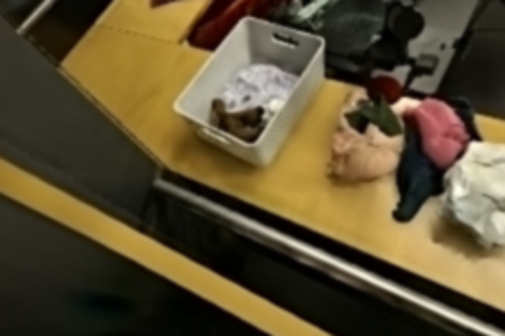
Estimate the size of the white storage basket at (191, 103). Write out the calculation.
True size ≈ 40.4 cm
Opposite edges: (215, 143), (291, 29)
Size in the image = √((291 - 215)² + (143 - 29)²) = 137 px
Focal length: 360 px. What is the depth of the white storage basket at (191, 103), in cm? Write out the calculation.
Depth = focal length · true size / size in the image = 360 · 40.4 / 137 = 106.2 cm
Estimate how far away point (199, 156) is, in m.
1.111
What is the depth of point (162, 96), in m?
1.273
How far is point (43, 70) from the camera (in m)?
0.562
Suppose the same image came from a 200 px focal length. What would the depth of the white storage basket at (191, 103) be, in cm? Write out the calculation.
Depth = focal length · true size / size in the image = 200 · 40.4 / 137 = 59.0 cm
